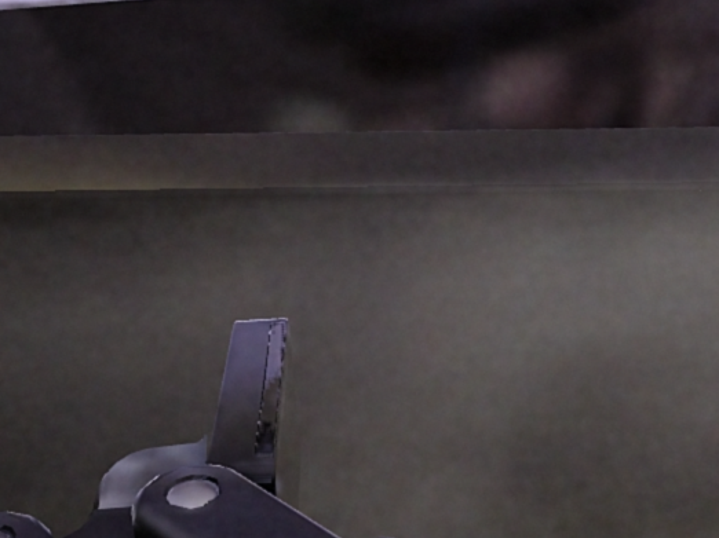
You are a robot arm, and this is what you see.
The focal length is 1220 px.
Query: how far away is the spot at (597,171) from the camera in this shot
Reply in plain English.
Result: Its depth is about 32.3 centimetres.
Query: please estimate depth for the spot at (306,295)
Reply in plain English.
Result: Around 34.3 centimetres.
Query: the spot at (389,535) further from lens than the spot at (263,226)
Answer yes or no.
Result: yes
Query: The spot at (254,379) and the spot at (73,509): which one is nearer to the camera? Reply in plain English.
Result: It looks like the spot at (254,379) is nearer.
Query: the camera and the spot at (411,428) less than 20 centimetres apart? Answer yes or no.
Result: no
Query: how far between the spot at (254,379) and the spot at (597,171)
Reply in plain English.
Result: ~20.3 centimetres
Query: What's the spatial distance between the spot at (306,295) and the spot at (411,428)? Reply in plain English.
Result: Somewhere around 6.8 centimetres.
